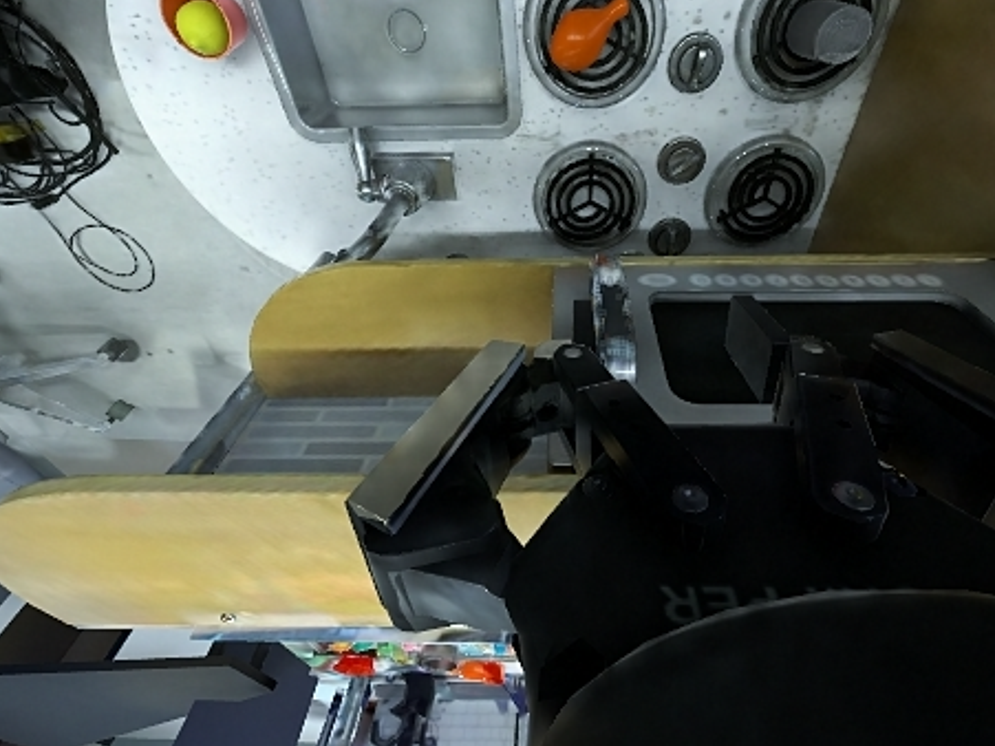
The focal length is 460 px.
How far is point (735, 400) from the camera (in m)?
0.232
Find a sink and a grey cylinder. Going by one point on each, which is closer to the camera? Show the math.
Sink: pixel (369, 38), depth ≈ 50.0 cm
Grey cylinder: pixel (817, 23), depth ≈ 37.2 cm
Comparison: 37.2 < 50.0
Answer: grey cylinder
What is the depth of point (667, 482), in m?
0.075
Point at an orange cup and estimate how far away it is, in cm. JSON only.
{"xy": [173, 1], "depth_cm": 40.2}
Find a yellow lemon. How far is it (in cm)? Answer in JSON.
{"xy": [201, 32], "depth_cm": 39.6}
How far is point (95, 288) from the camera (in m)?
1.316
